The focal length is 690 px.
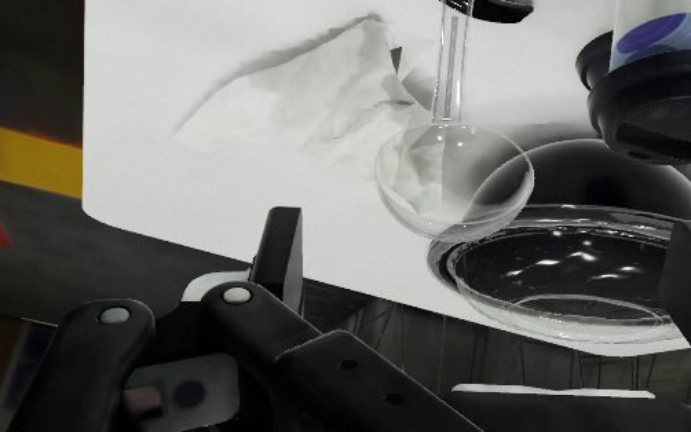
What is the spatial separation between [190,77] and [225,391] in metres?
0.471

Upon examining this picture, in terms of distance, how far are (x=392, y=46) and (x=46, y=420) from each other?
1.340 ft

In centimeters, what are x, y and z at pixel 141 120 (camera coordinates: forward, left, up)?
(64.3, 18.8, 8.9)

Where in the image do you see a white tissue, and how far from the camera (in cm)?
(365, 77), 47.8 cm

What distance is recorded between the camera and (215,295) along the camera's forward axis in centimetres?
11.6

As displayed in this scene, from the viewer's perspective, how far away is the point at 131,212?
904mm

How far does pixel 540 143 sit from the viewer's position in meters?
0.555

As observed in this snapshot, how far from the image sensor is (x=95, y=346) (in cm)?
10.4

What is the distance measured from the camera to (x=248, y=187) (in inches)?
29.69

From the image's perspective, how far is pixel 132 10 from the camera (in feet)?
1.581

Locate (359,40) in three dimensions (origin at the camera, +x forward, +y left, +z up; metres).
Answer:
(0.442, -0.009, 0.113)

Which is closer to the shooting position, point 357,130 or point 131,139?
point 357,130

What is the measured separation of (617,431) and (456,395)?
0.022 meters

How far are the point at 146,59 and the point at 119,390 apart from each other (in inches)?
18.92

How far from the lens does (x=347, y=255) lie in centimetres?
91.8

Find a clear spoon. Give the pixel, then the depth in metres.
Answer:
(478, 175), 0.259 metres

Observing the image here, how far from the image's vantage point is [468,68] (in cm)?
47.5
